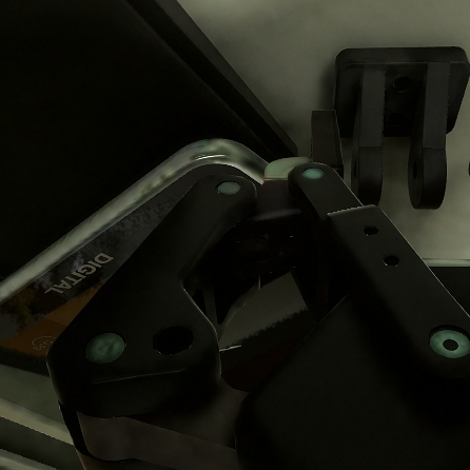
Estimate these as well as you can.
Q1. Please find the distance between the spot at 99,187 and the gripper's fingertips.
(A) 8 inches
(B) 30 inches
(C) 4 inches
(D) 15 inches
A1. (C)

